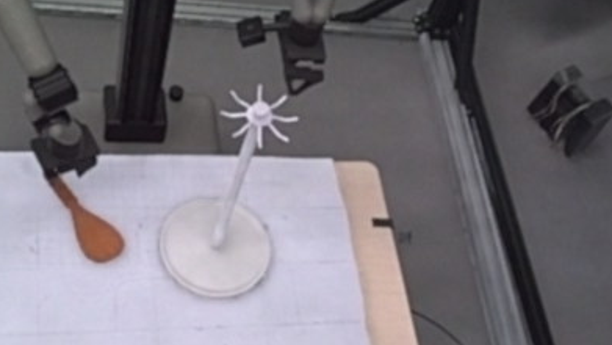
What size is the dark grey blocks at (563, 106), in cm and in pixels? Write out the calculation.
Actual size ≈ 23.4 cm
Edge pixels: (544, 86), (594, 138)
Apparent size = sqrt((594 - 544)^2 + (138 - 86)^2) = 72 px
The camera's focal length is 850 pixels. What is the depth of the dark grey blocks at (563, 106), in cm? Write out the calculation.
Distance from the camera = focal length * actual size / apparent size = 850 * 23.4 / 72 = 276.2 cm
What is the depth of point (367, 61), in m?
2.836
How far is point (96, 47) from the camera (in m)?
2.599
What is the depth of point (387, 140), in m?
2.685
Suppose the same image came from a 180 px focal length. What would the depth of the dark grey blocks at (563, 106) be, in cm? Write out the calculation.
Distance from the camera = focal length * actual size / apparent size = 180 * 23.4 / 72 = 58.5 cm
